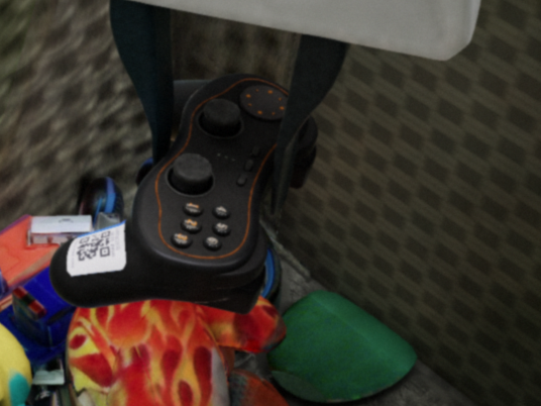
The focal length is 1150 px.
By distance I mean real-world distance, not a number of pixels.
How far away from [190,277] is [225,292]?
0.021m

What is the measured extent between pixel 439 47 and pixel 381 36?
0.078 ft

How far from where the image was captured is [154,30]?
1.618 feet

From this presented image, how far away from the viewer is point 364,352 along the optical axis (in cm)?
80.4

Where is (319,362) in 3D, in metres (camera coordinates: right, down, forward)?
(0.034, 0.110, 0.796)

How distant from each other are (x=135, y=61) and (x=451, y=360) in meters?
0.381

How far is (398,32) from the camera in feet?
1.490

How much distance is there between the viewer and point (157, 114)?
0.518 m

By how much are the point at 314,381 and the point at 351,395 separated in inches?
1.07

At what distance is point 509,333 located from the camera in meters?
0.734

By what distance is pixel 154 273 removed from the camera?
0.486 metres

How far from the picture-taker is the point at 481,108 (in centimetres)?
66.6

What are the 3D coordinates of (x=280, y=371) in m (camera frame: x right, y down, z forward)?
(0.007, 0.116, 0.793)

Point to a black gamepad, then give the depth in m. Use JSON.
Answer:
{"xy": [191, 214], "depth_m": 0.498}

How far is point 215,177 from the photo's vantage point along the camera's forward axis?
518mm
